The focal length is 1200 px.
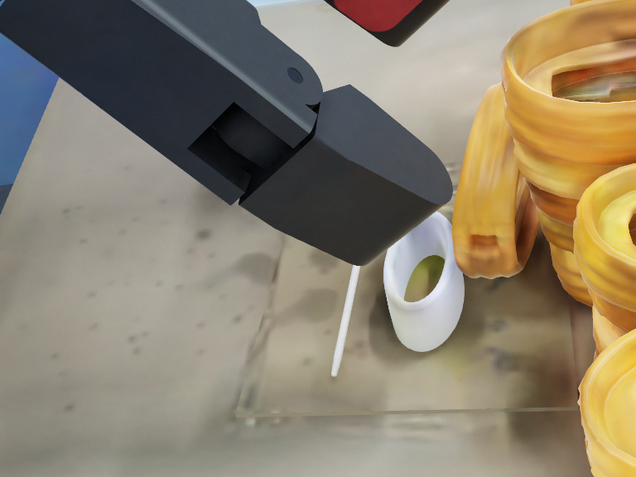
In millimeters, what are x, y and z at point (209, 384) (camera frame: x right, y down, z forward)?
(-41, 55, 454)

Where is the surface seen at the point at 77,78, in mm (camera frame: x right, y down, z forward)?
(-69, -46, 344)

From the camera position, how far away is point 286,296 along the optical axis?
477 mm

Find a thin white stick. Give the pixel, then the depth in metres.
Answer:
(348, 308), 0.460 metres

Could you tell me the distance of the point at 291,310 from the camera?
471mm

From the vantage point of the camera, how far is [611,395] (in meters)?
0.32

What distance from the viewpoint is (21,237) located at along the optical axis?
21.50 inches

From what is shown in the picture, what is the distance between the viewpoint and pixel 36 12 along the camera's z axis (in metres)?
0.33

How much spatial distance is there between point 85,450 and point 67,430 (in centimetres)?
1.4

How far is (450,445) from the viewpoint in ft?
1.34

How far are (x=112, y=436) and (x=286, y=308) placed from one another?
8.4 cm

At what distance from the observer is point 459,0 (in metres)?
0.62

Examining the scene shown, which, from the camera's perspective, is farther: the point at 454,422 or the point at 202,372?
the point at 202,372

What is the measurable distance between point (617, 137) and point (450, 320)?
0.320 ft

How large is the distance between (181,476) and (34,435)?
67mm

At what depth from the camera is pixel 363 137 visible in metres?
0.36

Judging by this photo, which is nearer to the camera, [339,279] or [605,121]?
[605,121]
